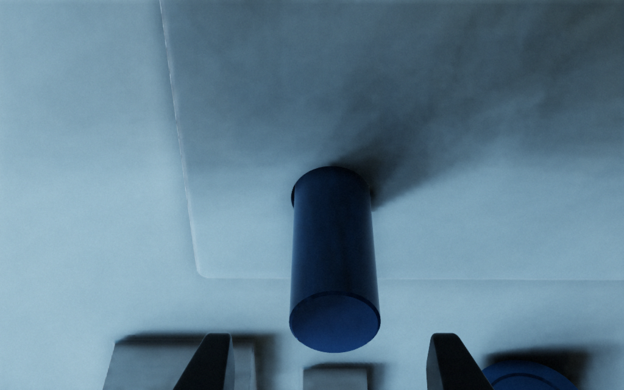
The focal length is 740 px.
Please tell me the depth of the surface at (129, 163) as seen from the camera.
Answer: Approx. 0.169m.
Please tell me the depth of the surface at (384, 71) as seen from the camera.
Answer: Approx. 0.138m.
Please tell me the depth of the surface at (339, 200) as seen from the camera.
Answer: Approx. 0.144m.
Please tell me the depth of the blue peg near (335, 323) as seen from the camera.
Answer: Approx. 0.129m.
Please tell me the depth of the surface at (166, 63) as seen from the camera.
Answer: Approx. 0.153m.
